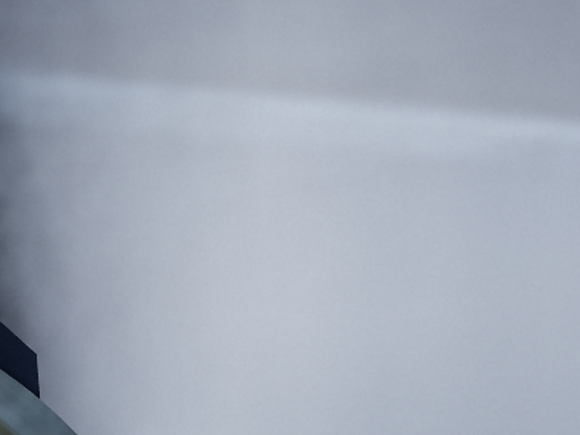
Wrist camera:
* **the spot at pixel (2, 29) distance from viewpoint (inches):** 6.6
* **lens-to-spot at pixel (40, 77) distance (inches):** 6.6
* **range the spot at pixel (352, 410) to the spot at pixel (40, 77) (inches):** 2.1
* **camera depth of the spot at pixel (403, 30) (inches):** 6.9
* **measured depth of the spot at pixel (352, 410) (inches):** 7.4
* **the spot at pixel (200, 203) distance from viewpoint (inches):** 6.9
* **distance from the spot at pixel (146, 370) to the spot at pixel (2, 29) (inches):** 1.7
